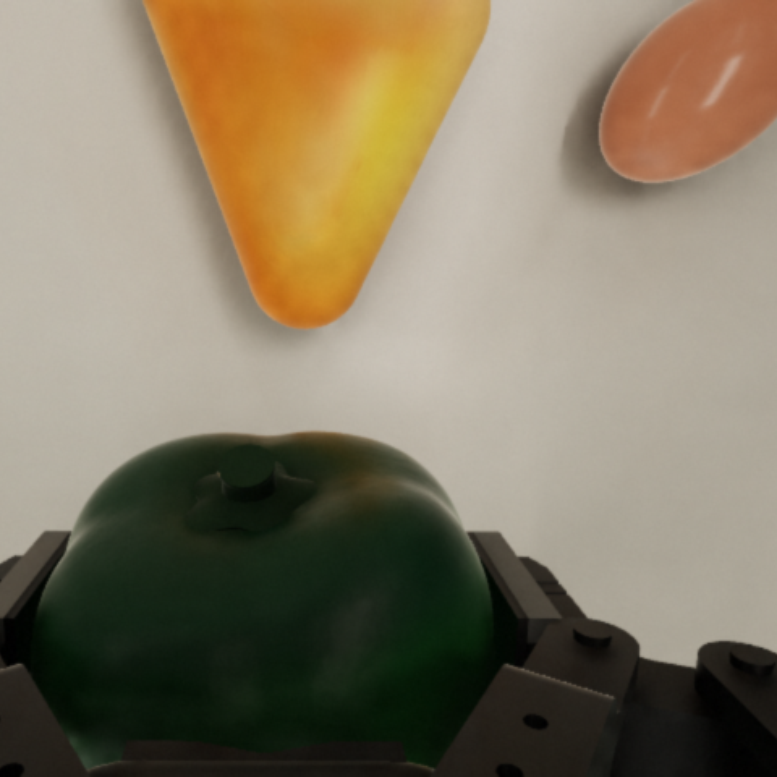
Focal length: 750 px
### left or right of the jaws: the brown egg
right

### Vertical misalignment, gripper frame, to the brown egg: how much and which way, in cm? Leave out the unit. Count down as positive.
-10.5

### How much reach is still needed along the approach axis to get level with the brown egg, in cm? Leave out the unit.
6.7

